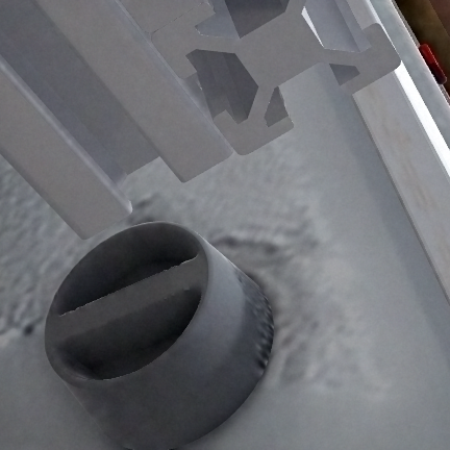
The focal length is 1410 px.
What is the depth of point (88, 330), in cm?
25.0
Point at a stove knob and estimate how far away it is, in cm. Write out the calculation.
Location: (142, 313)
Edges: (80, 259), (234, 412)
Apparent size = √((234 − 80)² + (412 − 259)²) = 217 px
Physical size ≈ 4.1 cm
Distance = focal length × physical size ÷ apparent size = 1410 × 4.1 ÷ 217 = 26.6 cm
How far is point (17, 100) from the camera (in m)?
0.141
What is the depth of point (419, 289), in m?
0.243
